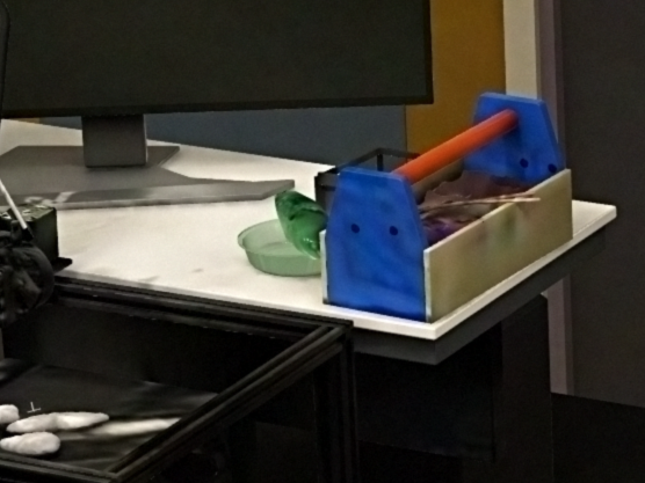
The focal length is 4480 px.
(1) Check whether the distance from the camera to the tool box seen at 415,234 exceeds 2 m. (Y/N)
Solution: Y.
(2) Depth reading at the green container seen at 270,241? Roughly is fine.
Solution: 4.1 m.
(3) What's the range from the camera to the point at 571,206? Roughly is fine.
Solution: 4.0 m.
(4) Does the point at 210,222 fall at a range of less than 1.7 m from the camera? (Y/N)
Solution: N.
